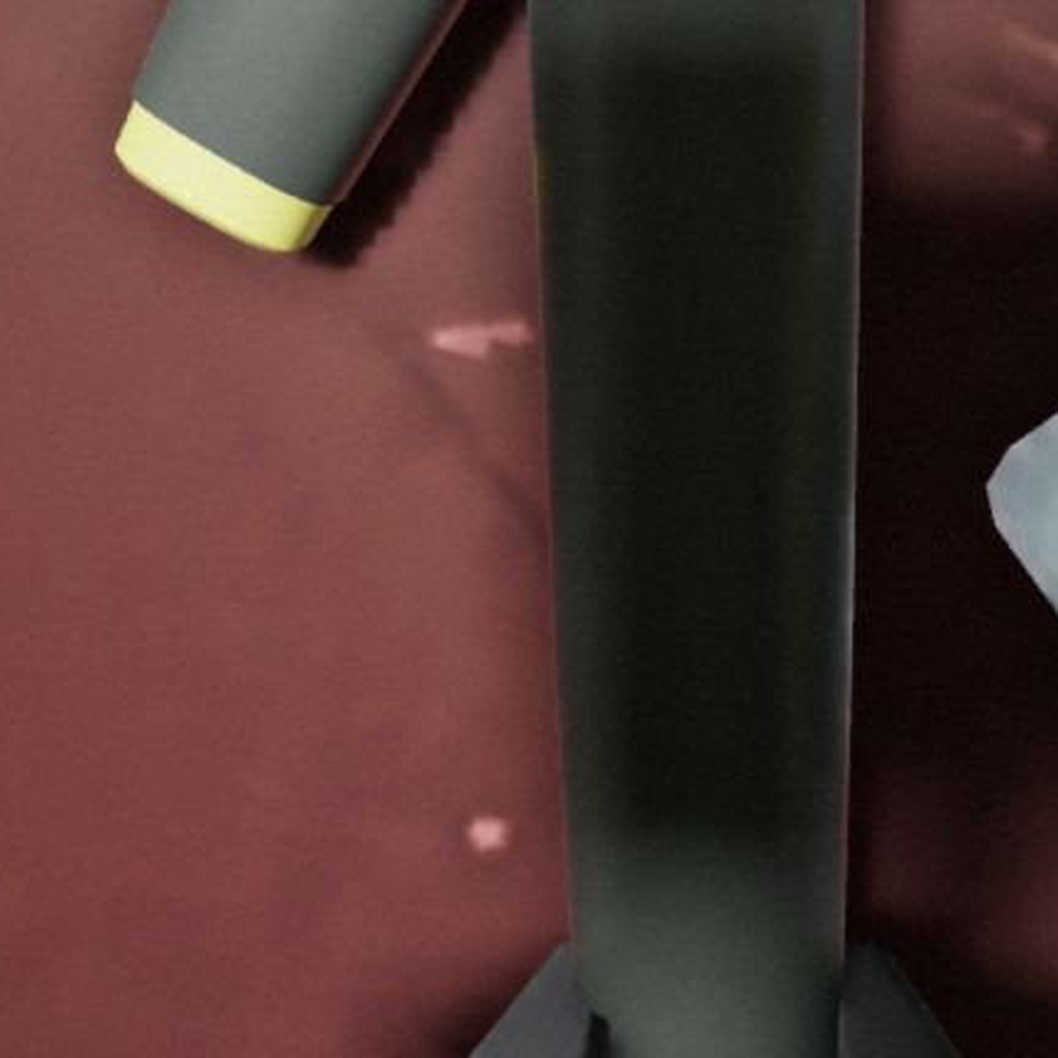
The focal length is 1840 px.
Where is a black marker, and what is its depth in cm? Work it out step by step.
Location: (677, 527)
Edge pixels: (548, 529), (854, 529)
Size in pixels = 854 - 548 = 306 px
Physical size ≈ 1.5 cm
Depth = focal length * physical size / size in pixels = 1840 * 1.5 / 306 = 9.0 cm
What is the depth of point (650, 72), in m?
0.076
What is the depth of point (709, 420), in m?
0.082
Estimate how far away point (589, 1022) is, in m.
0.096
